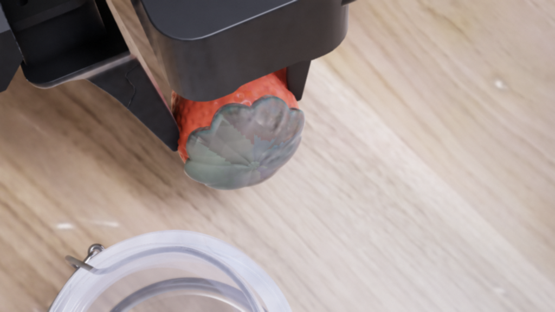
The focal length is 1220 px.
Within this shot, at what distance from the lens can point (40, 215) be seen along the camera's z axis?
469 millimetres

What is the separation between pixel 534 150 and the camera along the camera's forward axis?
479mm

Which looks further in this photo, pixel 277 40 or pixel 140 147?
pixel 140 147

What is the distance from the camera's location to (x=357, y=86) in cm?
48.4

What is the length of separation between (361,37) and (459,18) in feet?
0.133

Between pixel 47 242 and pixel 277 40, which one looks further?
pixel 47 242

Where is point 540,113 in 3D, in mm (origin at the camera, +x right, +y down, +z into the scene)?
(104, -17, 482)

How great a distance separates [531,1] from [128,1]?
0.533ft

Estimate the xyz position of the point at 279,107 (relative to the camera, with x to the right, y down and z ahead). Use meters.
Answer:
(0.001, -0.015, 0.388)

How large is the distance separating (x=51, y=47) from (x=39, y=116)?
14.8 cm

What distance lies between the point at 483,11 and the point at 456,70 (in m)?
0.028

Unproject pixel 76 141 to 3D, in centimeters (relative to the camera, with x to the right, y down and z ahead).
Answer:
(-7.8, -0.6, 47.6)

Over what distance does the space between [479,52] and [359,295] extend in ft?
0.359

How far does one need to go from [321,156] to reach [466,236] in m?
0.064

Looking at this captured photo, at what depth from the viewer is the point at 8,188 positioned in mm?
471

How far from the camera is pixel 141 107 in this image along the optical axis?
37.5 centimetres

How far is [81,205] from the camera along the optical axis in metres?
0.470

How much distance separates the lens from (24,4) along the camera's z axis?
12.93 inches

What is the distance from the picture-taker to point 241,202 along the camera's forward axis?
471 millimetres

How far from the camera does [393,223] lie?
470 millimetres

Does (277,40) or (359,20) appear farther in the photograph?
(359,20)
